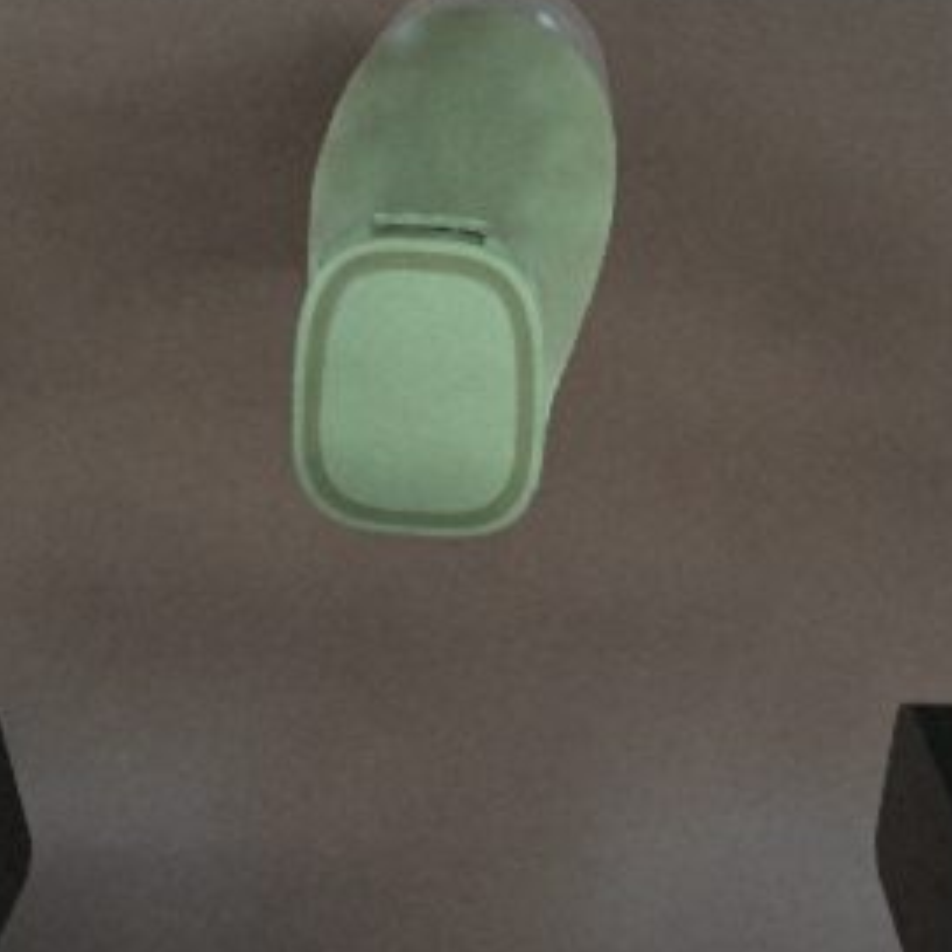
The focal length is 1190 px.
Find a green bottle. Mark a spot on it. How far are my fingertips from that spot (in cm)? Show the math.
Where the fingertips would meet: at (458, 693), depth: about 12.9 cm
Green bottle: at (509, 260), depth: about 17.8 cm
Ahead = object depth - fingertip depth = 17.8 - 12.9 = 4.9 cm
Right of the fingertips: about 0.4 cm
Down from the fingertips: about -5.5 cm
Total distance = sqrt(ahead^2 + right^2 + down^2) = sqrt(4.9^2 + 0.4^2 + (-5.5)^2) = 7.4 cm
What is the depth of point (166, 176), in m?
0.401
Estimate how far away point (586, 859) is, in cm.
55.0
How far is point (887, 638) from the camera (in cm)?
48.7
